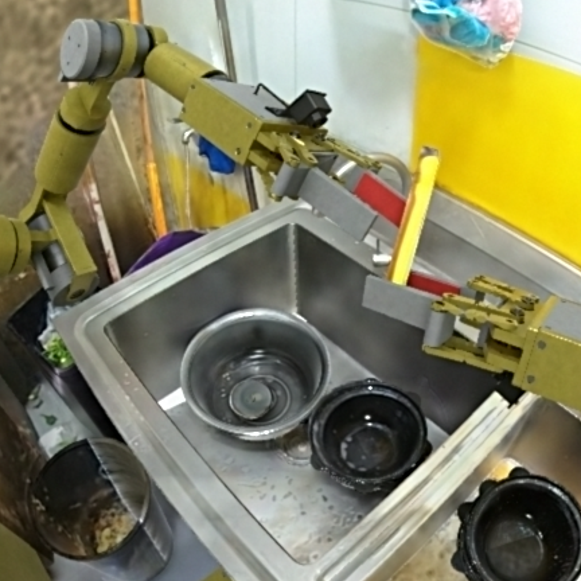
- Tell me the distance between the camera and the steel mixing bowl at 280,353. Measure in cm.
- Around 99 cm
- Which is closer to where the photo was taken from, the slop bucket at 101,502 or the black bowl at 386,424?
- The black bowl
- If you measured from the camera, would the yellow utensil at 425,179 or point 93,4 be closer?
- The yellow utensil at 425,179
